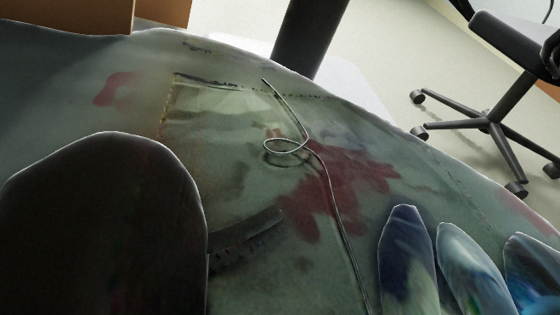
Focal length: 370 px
Q: Which is the closer of the two, the dark brown flat panel at pixel <85, 289> or the black office chair at pixel <557, 57>? Answer in a sentence.
A: I'd say the dark brown flat panel.
Q: What's the z-distance of the flat pointed panel at pixel <395, 255> from the camera? Give it in millimetres. Tell me briefly.
A: Roughly 367 millimetres from the viewpoint.
Q: how much farther is the point at <404, 94> compared to the point at <82, 31>
Give it in millimetres. Tell me briefly.
A: Something like 1347 millimetres.
Q: Where along the depth axis is the point at <182, 124>, counting from the camera? Give it in millimetres. Tell me briefly.
A: Close to 427 millimetres.
Q: Estimate how far from the lens the point at <318, 182> is. Give it in millimetres. Tell me briefly.
A: Looks like 438 millimetres.
Q: Please report the distance between the lens and the point at <31, 260>. Give it in millimetres. Answer in a sentence.
A: The depth is 227 millimetres.
Q: Next, the distance between the black office chair at pixel <557, 57> and the flat pointed panel at pixel <395, 255>. Give it in millimetres. Answer in a sentence.
A: The distance is about 1030 millimetres.
Q: Is the point at <371, 224> at a shallower depth than the point at <154, 20>? Write 1 for yes and 0 for no.
A: 1
